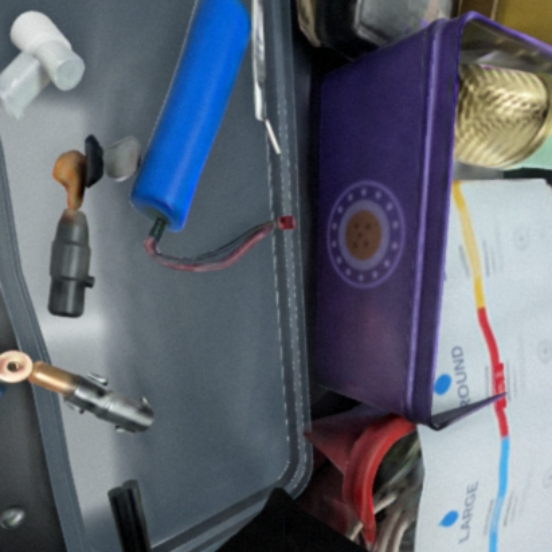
### How far away does the purple box at 407,157 sit from the point where this was shot, in centimeters? A rough figure will do. Number only.
14

### In this picture, how far from the camera is the metal fitting at 92,396, in centimeters? A rough figure will do. Number only.
11

### Give me the range from the camera to the thin black rod at 130,505. In centimeters, please. A rough figure will do. Number only.
11

### i need the depth for the point at 325,376
In centimeters, please. A rough figure will do. Number only.
17

### How far away does the point at 547,3 sit from the point where this was shot, in centimeters? A rough figure will do. Number only.
18

### Could you check if the blue cylindrical battery at 196,81 is closer to the camera than 30 centimeters? (Y/N)
Y

### Given 27 centimeters, is the mint green microphone at 543,124 nearer the camera than that? (Y/N)
Y

